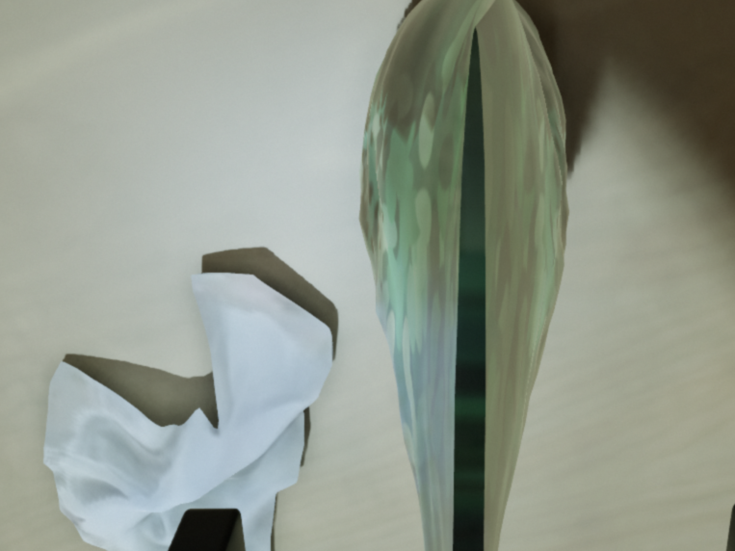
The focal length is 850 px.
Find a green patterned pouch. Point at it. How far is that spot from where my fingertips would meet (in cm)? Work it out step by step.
Where the fingertips would meet: at (484, 532), depth ≈ 12.3 cm
Green patterned pouch: at (442, 171), depth ≈ 14.4 cm
Ahead = object depth − fingertip depth = 14.4 − 12.3 = 2.1 cm
Right of the fingertips ≈ -0.7 cm
Down from the fingertips ≈ -5.4 cm
Distance = √(ahead² + right² + down²) = √(2.1² + (-0.7)² + (-5.4)²) = 5.8 cm
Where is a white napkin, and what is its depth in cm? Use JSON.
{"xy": [100, 473], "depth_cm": 33.7}
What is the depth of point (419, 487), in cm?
17.6
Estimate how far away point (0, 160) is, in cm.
29.7
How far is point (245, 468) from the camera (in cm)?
33.5
